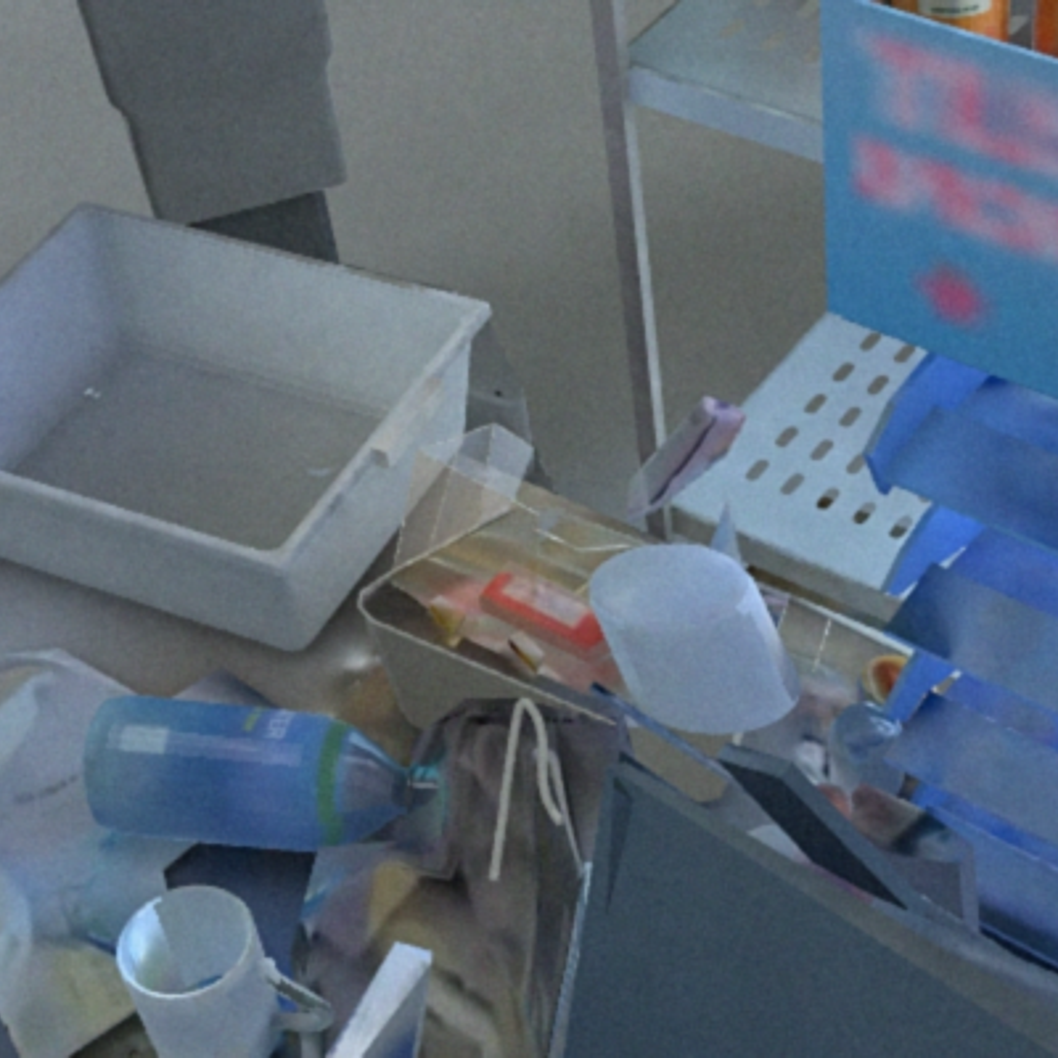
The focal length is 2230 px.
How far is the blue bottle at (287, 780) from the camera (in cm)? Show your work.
Actual size ≈ 19.6 cm
Opposite edges: (82, 760), (412, 793)
Apparent size = √((412 − 82)² + (793 − 760)²) = 332 px
Depth = focal length × actual size / apparent size = 2230 × 19.6 / 332 = 131.7 cm
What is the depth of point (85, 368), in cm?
170.7
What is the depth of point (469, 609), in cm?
139.2
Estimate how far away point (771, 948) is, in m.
0.961
